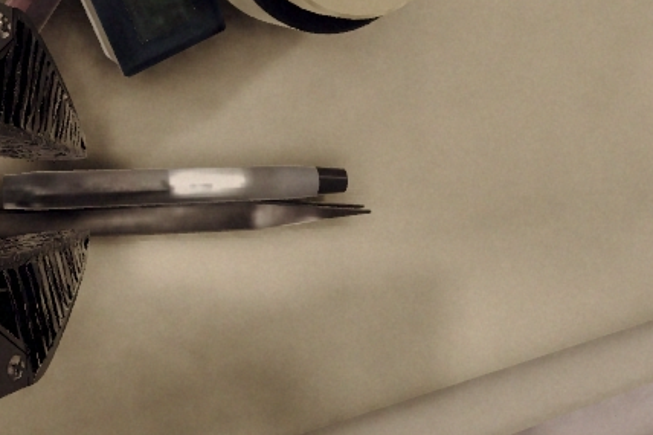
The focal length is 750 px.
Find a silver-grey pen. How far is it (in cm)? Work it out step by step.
Pixel: (252, 188)
Edge pixels: (3, 191), (318, 183)
Apparent size = √((318 − 3)² + (191 − 183)²) = 315 px
Real size ≈ 8.7 cm
Distance from the camera = focal length × real size / apparent size = 750 × 8.7 / 315 = 20.7 cm
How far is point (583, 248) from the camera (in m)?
0.289
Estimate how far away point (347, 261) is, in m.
0.251
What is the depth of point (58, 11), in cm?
19.9
